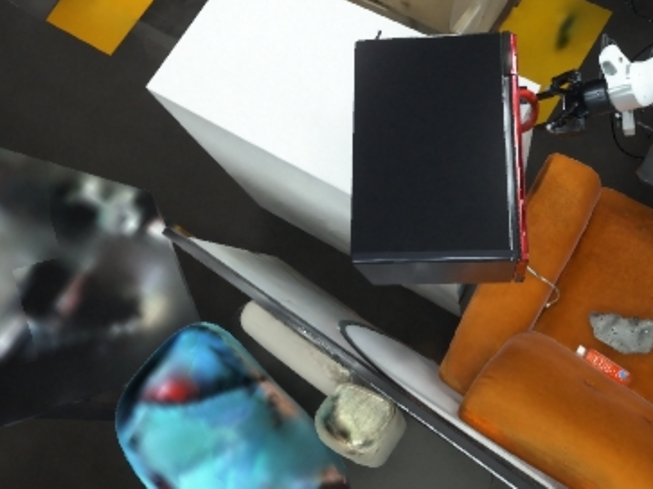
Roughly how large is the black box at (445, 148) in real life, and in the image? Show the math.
True size: about 51.4 cm
Edge pixels: (445, 34), (445, 283)
Size in the image = 283 - 34 = 249 px
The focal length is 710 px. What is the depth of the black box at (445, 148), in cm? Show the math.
Depth = focal length * true size / size in the image = 710 * 51.4 / 249 = 146.6 cm
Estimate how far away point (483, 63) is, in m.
1.442
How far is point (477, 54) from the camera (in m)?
1.449
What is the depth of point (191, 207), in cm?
288.9
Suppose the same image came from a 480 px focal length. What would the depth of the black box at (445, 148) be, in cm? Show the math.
Depth = focal length * true size / size in the image = 480 * 51.4 / 249 = 99.1 cm
